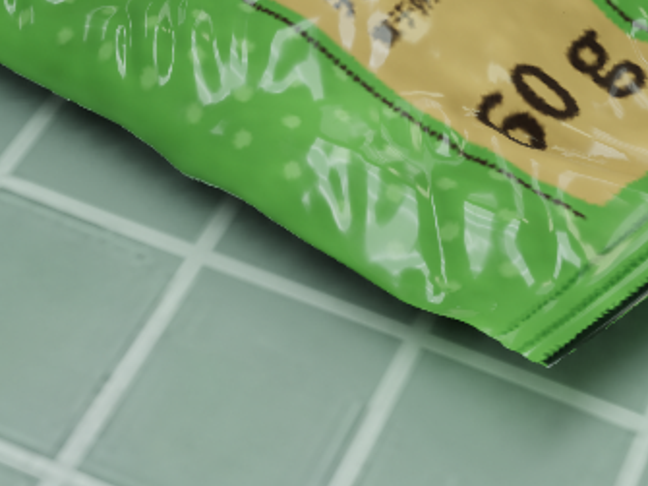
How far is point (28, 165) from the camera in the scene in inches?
12.81

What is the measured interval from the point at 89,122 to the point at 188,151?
2.8 cm

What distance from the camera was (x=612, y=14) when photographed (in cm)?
33.6

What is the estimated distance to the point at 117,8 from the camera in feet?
1.052

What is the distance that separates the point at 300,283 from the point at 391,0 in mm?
49

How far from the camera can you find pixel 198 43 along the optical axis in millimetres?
314

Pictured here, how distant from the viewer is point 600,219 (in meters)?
0.300

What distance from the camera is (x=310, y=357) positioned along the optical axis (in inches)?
11.87

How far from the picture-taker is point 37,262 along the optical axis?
1.022 feet

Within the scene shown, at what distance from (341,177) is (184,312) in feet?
0.107

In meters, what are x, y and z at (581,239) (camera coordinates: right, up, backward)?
(0.039, 0.001, -0.297)

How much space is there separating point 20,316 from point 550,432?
84 millimetres

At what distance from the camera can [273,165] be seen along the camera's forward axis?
0.305m

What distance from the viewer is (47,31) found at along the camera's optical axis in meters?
0.322

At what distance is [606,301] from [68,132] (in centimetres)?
9.9

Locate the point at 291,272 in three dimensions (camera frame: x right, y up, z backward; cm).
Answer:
(-0.5, -0.5, -31.3)

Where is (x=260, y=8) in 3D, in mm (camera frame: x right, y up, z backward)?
(-10, 38, -318)
